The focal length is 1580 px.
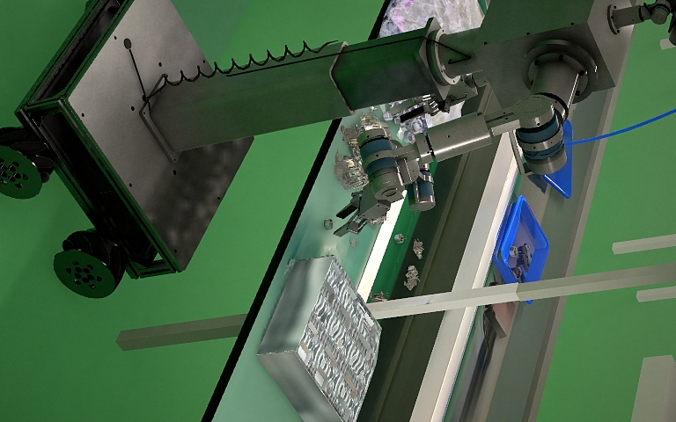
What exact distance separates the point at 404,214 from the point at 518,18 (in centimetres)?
89.8

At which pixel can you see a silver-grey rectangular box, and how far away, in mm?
(333,320), 3657 mm

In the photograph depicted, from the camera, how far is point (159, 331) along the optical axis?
425.5 centimetres

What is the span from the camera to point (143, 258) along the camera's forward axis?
13.652ft

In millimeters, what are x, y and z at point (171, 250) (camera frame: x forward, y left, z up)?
(4072, 431, -101)

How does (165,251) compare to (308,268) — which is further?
(165,251)

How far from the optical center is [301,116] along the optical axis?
3.895 metres

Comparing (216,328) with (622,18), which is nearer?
(622,18)

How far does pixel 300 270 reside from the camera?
3722 mm

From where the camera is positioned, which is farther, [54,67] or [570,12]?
[54,67]

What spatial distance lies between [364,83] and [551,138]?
0.657m

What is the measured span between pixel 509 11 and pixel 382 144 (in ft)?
1.697

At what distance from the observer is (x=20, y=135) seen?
12.750 ft

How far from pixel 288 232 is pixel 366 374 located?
388mm

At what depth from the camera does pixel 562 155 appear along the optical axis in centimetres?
330.6

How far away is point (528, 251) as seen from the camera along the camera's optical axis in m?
4.222

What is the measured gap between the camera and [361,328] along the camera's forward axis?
3.761 meters

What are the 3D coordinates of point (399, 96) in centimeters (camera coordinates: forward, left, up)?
(376.7, -14.6, 27.4)
